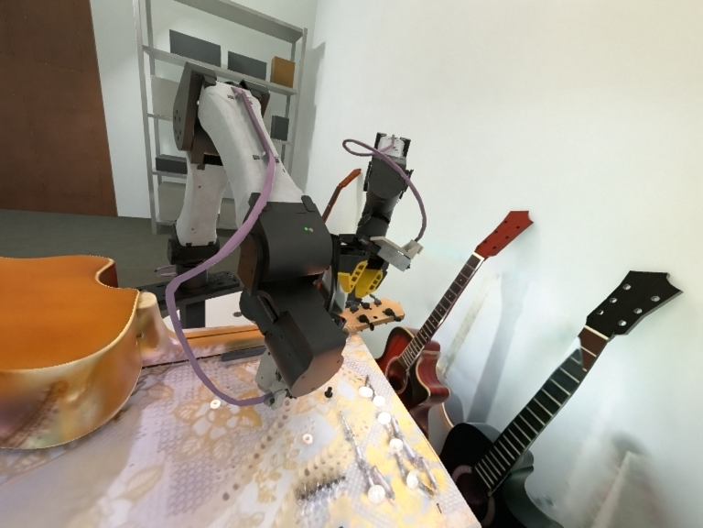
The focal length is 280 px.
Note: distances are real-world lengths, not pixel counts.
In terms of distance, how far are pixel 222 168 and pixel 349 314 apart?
38.0cm

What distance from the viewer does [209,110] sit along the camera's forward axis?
0.309m

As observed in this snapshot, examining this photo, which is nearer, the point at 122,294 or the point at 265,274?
the point at 265,274

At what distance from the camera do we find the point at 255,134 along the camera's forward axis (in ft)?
0.973

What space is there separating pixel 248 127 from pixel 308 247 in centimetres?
15.5

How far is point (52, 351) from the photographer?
0.919ft

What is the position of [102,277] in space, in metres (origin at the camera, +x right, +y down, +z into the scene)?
(-0.388, 0.021, 0.430)

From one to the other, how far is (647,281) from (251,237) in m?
0.729

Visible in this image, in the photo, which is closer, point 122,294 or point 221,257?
point 221,257

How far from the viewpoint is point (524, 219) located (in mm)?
761

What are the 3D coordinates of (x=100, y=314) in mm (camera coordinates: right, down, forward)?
(-313, 63, 344)

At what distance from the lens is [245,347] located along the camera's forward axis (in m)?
0.484

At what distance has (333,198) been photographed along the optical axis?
168.9 centimetres

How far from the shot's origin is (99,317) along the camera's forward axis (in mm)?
339

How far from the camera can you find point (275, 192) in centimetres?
26.4

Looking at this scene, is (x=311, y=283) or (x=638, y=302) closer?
(x=311, y=283)

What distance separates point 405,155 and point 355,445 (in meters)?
0.655

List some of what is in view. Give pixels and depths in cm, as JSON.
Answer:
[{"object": "red sunburst acoustic guitar", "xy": [417, 368], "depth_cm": 91.2}, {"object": "black acoustic guitar", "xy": [481, 468], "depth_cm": 66.1}]
